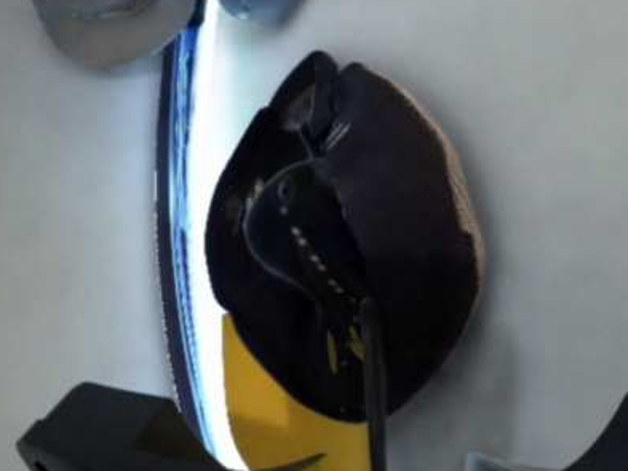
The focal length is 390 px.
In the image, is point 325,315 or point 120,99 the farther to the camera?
point 120,99

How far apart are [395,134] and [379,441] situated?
0.370 ft

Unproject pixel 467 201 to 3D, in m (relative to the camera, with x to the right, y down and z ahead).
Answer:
(0.059, -0.013, 0.142)

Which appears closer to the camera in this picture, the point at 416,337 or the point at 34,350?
the point at 416,337

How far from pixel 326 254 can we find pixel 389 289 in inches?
2.17

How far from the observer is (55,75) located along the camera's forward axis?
0.332 metres

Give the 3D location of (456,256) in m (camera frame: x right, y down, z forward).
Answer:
(0.051, 0.008, 0.134)

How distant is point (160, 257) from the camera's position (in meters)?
0.351

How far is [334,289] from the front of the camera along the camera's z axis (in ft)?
0.642

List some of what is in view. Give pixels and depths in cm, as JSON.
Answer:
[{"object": "black cap", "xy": [321, 219], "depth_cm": 16.7}]

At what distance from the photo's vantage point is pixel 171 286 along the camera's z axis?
348 mm

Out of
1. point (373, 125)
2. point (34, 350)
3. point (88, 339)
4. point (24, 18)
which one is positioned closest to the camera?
point (373, 125)

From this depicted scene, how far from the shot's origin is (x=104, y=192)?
34.1cm

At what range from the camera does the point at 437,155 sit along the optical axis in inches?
5.52

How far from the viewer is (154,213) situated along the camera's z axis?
14.49 inches

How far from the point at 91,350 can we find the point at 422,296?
29.0cm

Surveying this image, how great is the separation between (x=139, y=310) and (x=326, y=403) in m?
0.210

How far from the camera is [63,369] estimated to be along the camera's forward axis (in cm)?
26.9
